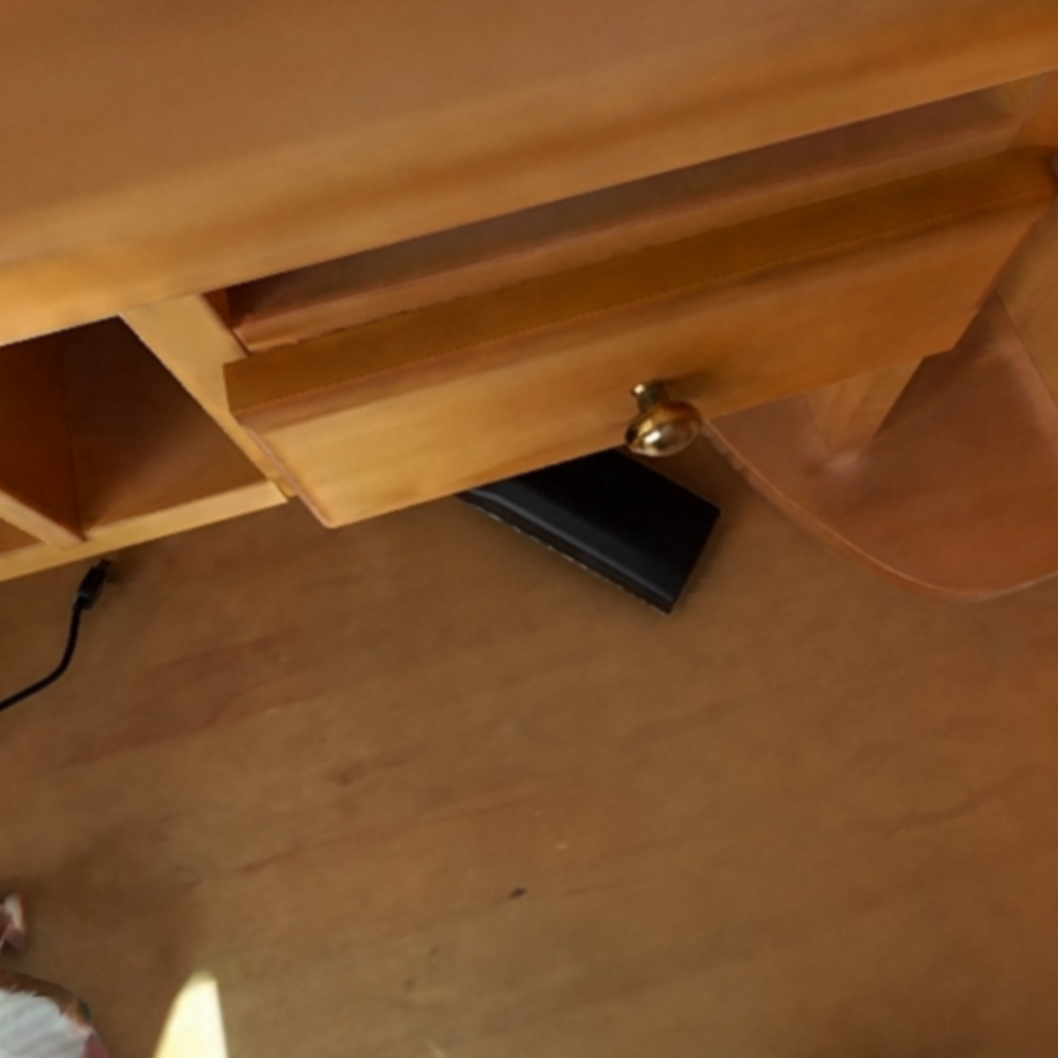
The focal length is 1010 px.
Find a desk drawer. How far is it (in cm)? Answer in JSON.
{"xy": [365, 451], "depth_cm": 26.5}
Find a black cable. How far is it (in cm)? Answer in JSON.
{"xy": [80, 602], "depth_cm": 43.5}
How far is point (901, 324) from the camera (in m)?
0.294
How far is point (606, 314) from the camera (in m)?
0.244
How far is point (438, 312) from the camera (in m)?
0.245
